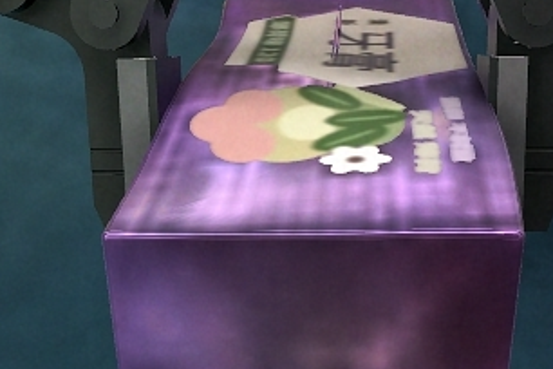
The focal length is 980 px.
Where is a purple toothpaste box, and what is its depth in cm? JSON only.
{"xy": [376, 178], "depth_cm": 14.3}
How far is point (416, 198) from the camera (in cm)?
13.6
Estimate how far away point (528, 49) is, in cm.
17.1
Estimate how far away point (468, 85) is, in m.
0.177
